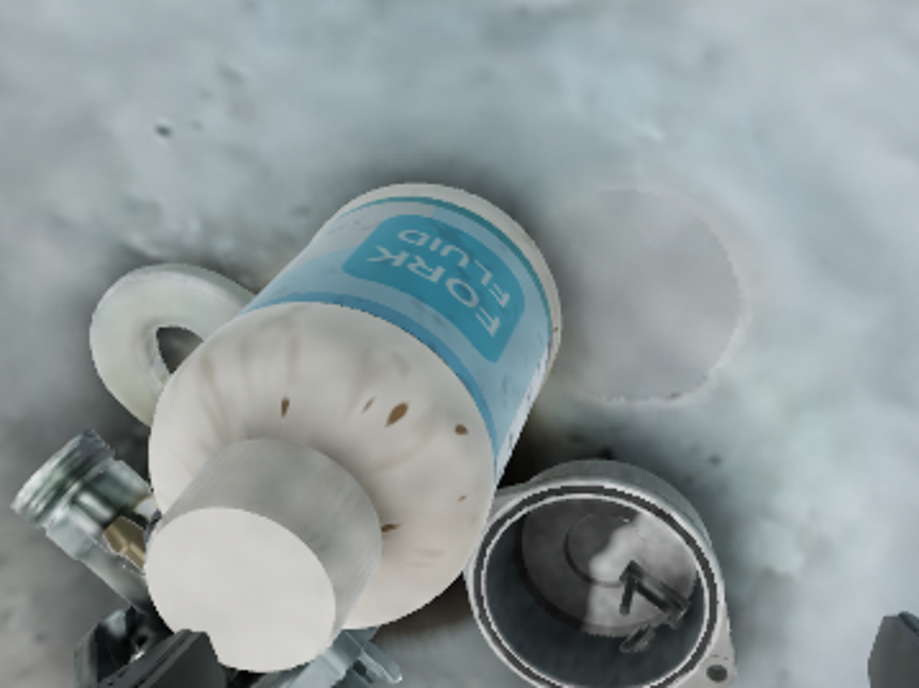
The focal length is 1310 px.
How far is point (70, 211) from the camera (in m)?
0.273
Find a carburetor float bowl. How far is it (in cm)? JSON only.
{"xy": [595, 594], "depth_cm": 30.2}
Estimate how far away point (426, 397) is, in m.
0.197
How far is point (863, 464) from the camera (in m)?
0.269
